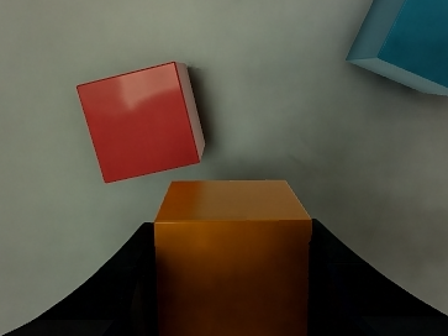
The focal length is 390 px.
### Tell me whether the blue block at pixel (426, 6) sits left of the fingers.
No.

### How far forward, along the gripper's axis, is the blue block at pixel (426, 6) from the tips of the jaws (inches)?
1.8 in.

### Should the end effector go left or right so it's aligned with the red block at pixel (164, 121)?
Left.

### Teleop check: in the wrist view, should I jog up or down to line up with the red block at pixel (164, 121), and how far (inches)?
1.0 in up.

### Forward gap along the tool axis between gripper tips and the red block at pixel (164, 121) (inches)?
1.6 in.

